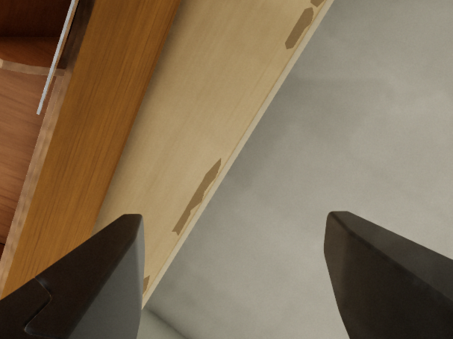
The distance from the fingertips to the spot at (x=415, y=54) is 23.0 cm.
Going by the hand-eye camera, the hand must shift toward the spot at (x=292, y=236) down.
The side offset from the fingertips to the spot at (x=292, y=236) works out to 6.0 cm right.
Seen from the camera, the spot at (x=292, y=236) lies at a depth of 34.8 cm.
